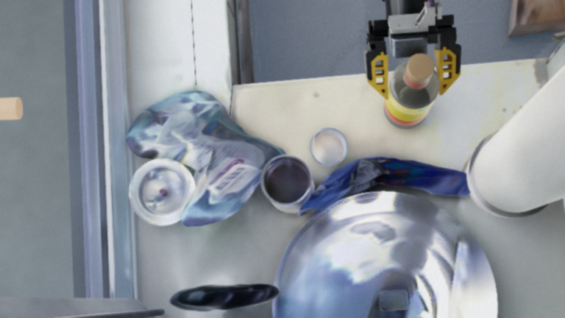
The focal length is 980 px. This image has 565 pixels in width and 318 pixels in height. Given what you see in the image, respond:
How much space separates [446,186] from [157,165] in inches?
14.98

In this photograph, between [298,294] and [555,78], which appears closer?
[555,78]

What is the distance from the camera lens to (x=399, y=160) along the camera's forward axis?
131.6 centimetres

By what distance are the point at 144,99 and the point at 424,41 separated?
0.43m

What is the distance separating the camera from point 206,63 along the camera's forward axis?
137.0cm

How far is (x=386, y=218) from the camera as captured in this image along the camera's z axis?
126.7 cm

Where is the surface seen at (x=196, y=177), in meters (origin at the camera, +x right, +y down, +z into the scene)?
(-0.114, 0.025, 1.295)

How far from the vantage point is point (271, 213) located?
4.377ft

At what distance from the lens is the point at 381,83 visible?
1229 mm

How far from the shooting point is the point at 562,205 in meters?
1.31

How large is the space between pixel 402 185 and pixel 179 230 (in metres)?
0.31

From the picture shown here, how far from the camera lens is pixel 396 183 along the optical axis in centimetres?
130.7

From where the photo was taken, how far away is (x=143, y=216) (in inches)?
50.42

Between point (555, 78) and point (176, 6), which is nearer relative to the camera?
point (555, 78)

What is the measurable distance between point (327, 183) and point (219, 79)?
21.3 cm

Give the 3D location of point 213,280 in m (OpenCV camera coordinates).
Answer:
(-0.093, 0.163, 1.326)

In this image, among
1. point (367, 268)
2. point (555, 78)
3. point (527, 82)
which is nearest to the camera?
point (555, 78)

